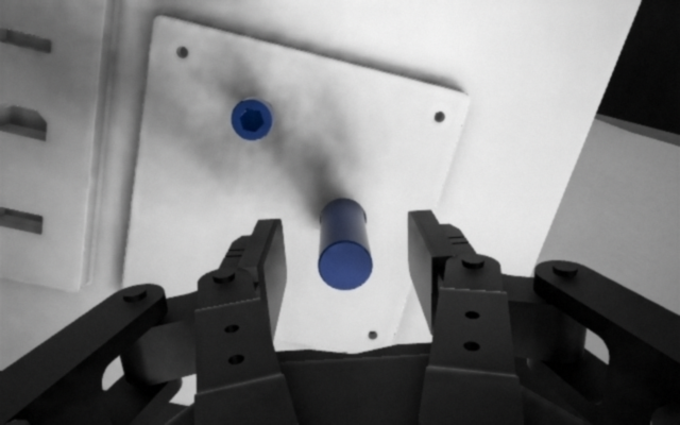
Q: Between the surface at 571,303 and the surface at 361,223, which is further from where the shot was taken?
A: the surface at 361,223
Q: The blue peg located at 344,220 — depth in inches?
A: 6.4 inches
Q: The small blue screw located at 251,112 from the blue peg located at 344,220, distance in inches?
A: 1.8 inches
